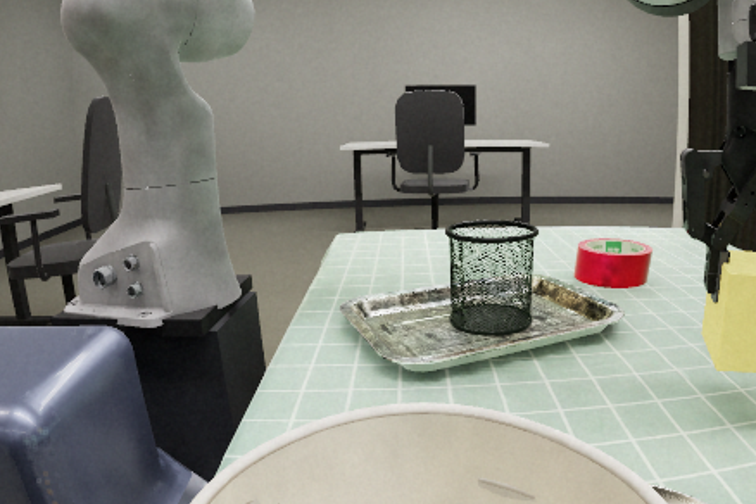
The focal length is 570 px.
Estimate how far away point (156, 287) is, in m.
0.546
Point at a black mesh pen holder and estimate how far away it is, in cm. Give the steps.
Position in the image: (518, 325)
Edge pixels: (450, 277), (531, 277)
Span in the image = 531 - 450 = 81 px
True span ≈ 7.7 cm
Distance from the camera = focal length * true span / span in the image = 570 * 7.7 / 81 = 54.2 cm
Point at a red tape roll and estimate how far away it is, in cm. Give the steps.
Position in the image: (620, 264)
Edge pixels: (576, 258), (648, 268)
Span in the image = sqrt((648 - 576)^2 + (268 - 258)^2) = 73 px
True span ≈ 9.4 cm
Distance from the camera = focal length * true span / span in the image = 570 * 9.4 / 73 = 73.4 cm
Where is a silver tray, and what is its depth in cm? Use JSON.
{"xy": [409, 315], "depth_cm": 59.6}
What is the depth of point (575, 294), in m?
0.612
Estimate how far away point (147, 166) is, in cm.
52.3
